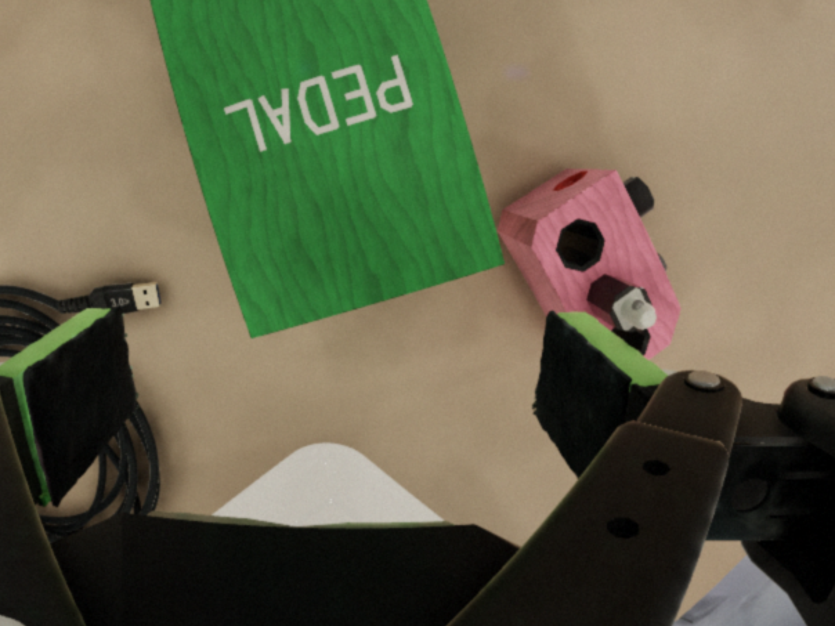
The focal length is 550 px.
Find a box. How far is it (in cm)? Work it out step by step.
Pixel: (288, 42)
Endpoints: (189, 147), (449, 69)
Size in the image = sqrt((449 - 189)**2 + (147 - 69)**2) = 271 px
Real size ~ 7.3 cm
Distance = focal length * real size / size in the image = 550 * 7.3 / 271 = 14.8 cm
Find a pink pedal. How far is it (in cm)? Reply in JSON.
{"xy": [574, 238], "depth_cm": 22.1}
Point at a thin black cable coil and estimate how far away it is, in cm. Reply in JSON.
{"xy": [126, 293], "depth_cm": 24.1}
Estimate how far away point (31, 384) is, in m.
0.069
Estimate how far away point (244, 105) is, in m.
0.140
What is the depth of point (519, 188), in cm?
24.6
